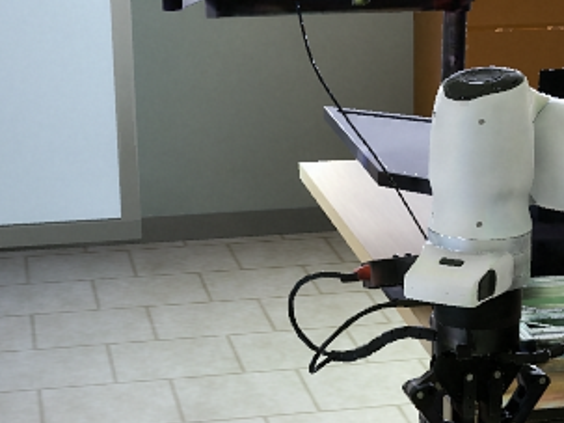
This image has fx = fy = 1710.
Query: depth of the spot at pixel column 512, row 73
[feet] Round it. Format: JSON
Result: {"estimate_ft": 5}
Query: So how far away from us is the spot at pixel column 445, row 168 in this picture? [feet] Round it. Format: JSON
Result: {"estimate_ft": 5}
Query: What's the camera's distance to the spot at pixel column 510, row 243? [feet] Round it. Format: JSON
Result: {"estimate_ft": 5}
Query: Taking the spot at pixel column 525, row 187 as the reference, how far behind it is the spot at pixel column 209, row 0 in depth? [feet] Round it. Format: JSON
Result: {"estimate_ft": 2}
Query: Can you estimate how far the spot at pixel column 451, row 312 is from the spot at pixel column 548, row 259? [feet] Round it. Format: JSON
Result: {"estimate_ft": 2}
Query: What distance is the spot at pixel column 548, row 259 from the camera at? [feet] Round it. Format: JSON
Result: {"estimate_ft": 7}
